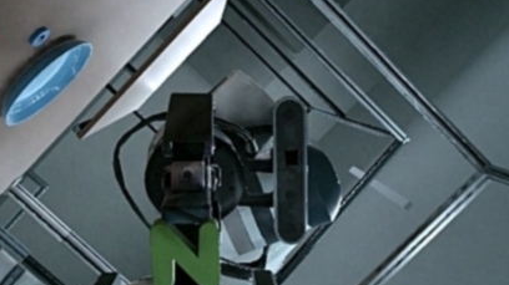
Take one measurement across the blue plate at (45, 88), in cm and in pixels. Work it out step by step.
Actual size: about 17.9 cm
Edge pixels: (5, 119), (83, 41)
Size in the image = sqrt((83 - 5)^2 + (119 - 41)^2) = 110 px
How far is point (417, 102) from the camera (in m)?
1.377
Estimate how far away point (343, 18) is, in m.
1.343
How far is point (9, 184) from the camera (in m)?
1.363
